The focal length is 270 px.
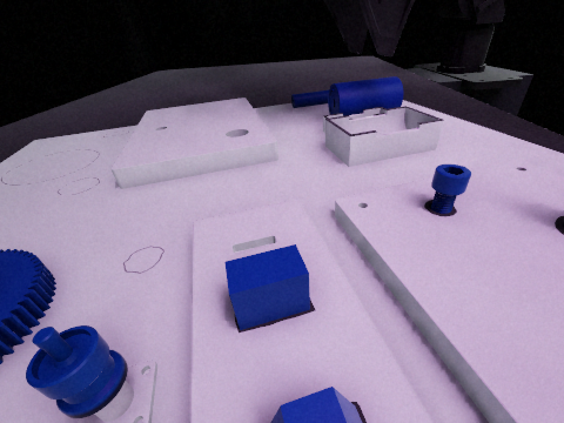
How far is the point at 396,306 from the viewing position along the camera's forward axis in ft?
0.286

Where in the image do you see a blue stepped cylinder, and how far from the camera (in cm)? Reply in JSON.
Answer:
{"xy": [55, 367], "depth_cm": 5.5}

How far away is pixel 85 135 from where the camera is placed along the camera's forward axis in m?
0.274

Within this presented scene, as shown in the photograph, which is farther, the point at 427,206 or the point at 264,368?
the point at 427,206

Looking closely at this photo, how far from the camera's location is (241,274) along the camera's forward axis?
7.1cm

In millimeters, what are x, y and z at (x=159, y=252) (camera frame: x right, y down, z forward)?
(-54, 18, 119)

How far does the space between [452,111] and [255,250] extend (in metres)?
0.276

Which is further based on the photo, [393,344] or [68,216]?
[68,216]

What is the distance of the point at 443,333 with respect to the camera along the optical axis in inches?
2.75

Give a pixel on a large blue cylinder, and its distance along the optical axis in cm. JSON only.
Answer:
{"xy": [357, 95], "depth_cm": 22.6}

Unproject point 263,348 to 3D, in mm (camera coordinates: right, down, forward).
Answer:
(-5, 36, 71)

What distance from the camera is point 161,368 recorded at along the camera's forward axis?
3.05 inches

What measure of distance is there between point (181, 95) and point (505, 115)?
434mm

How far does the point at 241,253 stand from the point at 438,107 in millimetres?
287

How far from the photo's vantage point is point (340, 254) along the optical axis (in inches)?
4.27

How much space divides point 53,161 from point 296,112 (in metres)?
0.222

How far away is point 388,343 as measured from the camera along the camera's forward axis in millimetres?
77

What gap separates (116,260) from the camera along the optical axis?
117 mm

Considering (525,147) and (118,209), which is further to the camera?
(525,147)

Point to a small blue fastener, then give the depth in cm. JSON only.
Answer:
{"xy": [447, 179], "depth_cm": 10.1}

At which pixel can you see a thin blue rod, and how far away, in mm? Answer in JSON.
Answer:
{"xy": [316, 98], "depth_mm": 293}
